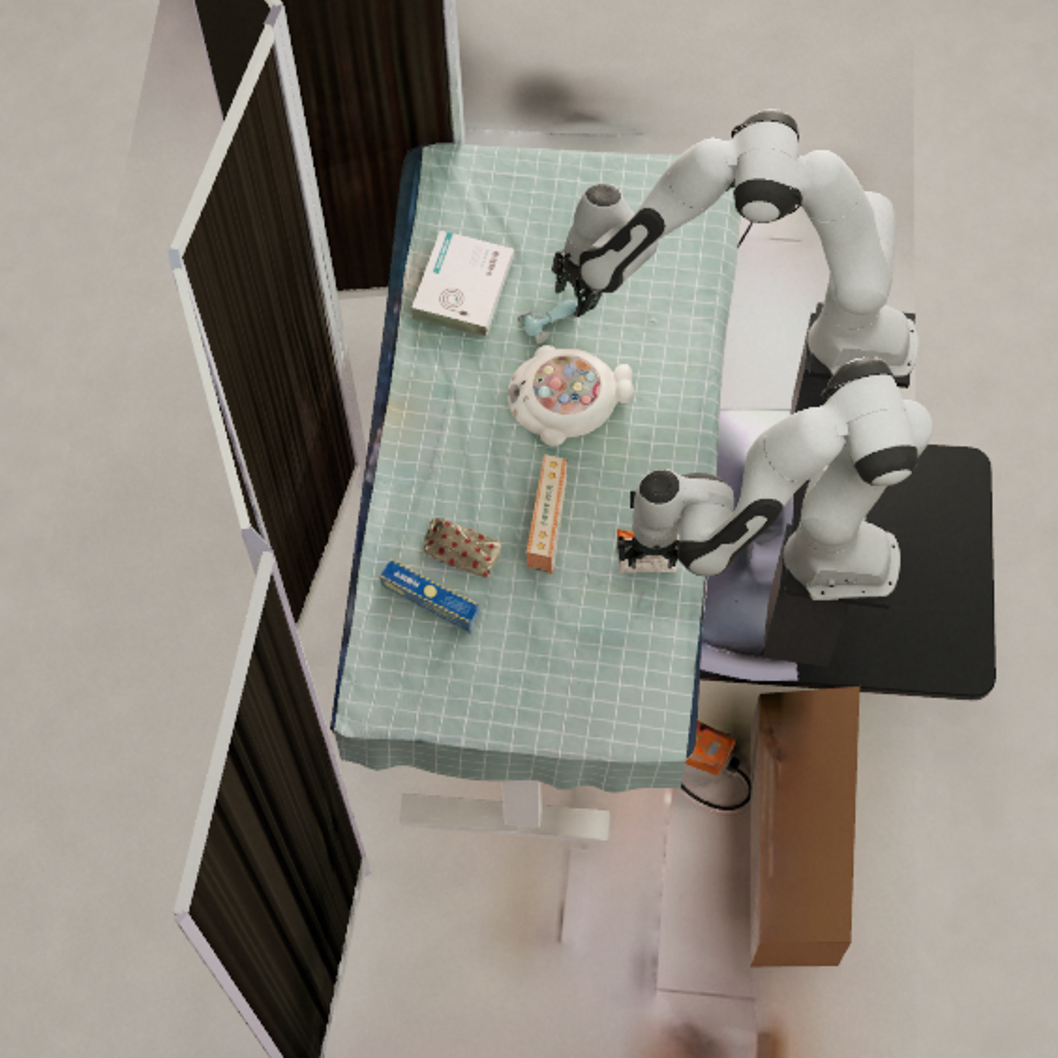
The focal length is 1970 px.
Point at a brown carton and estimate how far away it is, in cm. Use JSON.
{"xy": [815, 860], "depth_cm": 418.3}
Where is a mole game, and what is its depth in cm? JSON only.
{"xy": [539, 389], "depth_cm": 408.1}
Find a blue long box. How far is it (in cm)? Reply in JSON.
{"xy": [421, 586], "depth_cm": 390.7}
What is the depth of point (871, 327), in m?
3.979
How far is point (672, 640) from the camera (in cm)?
386.8
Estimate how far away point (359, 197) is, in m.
4.616
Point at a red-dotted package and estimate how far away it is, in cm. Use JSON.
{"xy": [468, 548], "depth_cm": 393.9}
